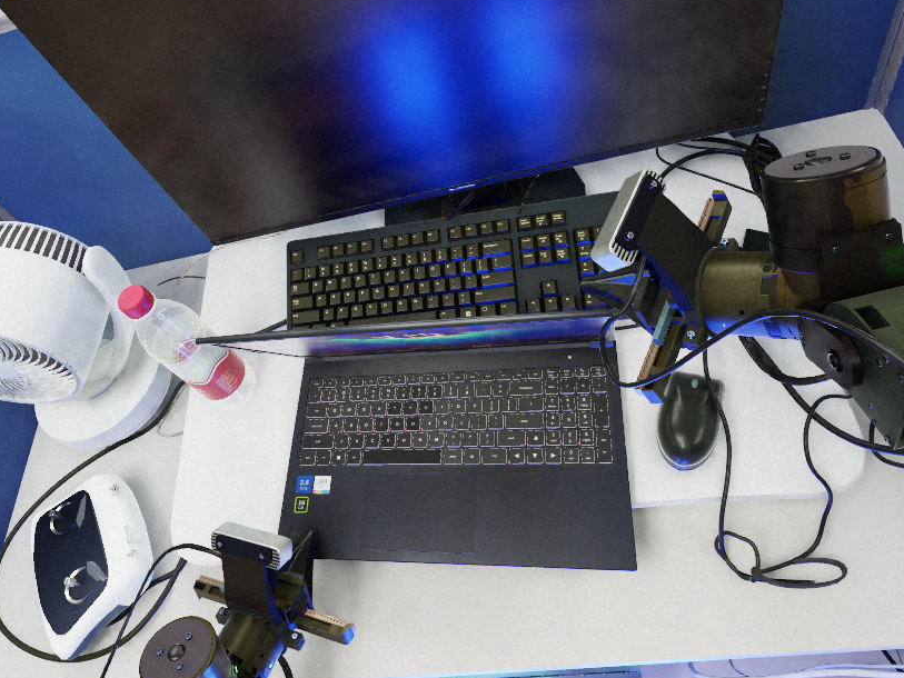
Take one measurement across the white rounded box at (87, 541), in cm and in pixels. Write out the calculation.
Real size ≈ 16.5 cm
Edge pixels: (77, 488), (105, 627)
Size in the image = sqrt((105 - 77)^2 + (627 - 488)^2) = 142 px
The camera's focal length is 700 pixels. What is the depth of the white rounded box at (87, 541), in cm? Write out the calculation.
Depth = focal length * real size / size in the image = 700 * 16.5 / 142 = 81.3 cm
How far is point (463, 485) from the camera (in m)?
0.70
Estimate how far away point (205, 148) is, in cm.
70.1
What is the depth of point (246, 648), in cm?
59.9
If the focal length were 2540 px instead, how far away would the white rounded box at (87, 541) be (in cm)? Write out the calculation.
Depth = focal length * real size / size in the image = 2540 * 16.5 / 142 = 295.1 cm
